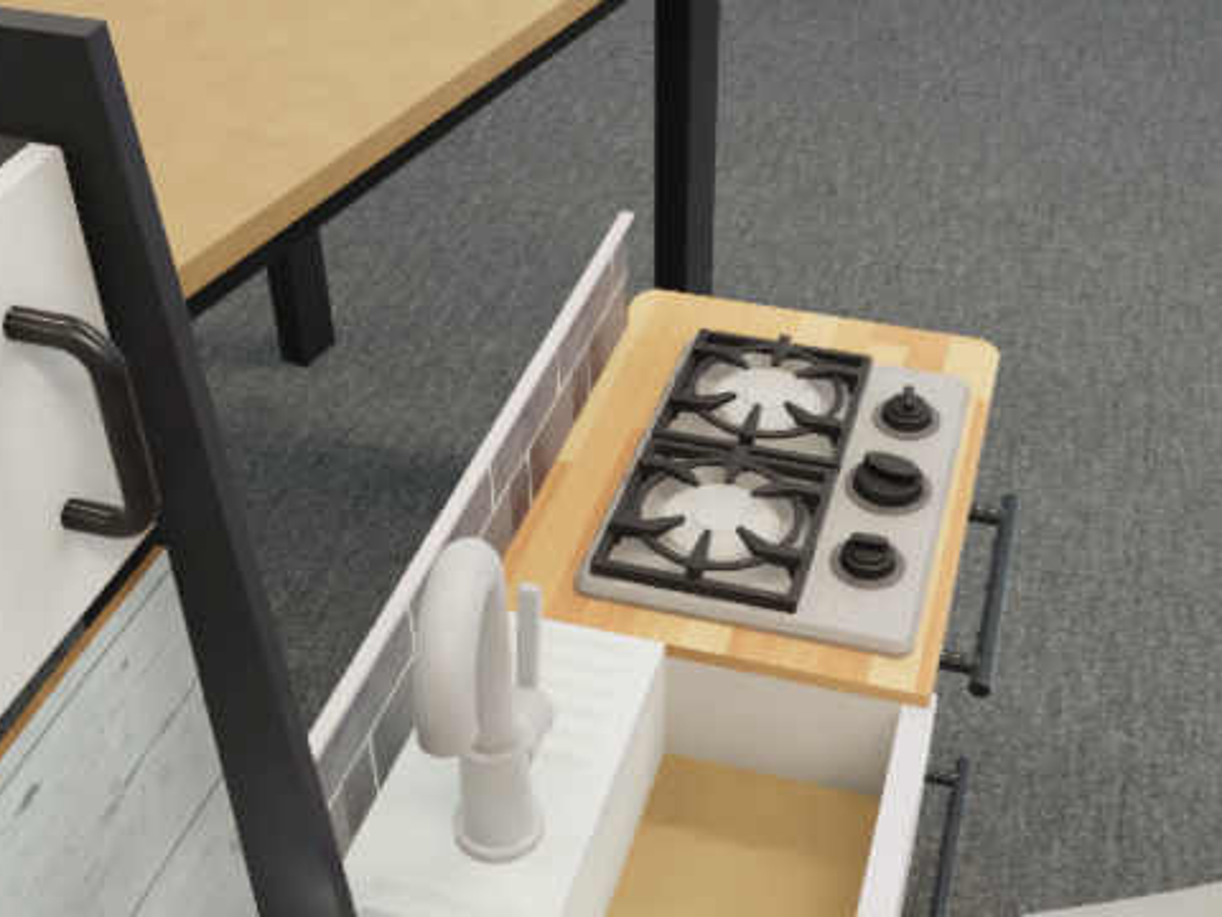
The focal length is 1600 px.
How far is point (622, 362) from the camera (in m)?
1.205
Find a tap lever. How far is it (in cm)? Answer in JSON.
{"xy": [528, 638], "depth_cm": 85.2}
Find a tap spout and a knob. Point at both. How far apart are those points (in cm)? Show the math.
Tap spout: pixel (467, 576), depth ≈ 69.4 cm
Knob: pixel (882, 480), depth ≈ 106.1 cm
Difference in the image plane ≈ 23.0 cm
Depth difference = 106.1 − 69.4 = 36.7 cm
Distance = √(difference in the image plane² + depth difference²) = √(23.0² + 36.7²) = 43.3 cm
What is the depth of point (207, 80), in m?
1.141
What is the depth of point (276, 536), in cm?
184.0
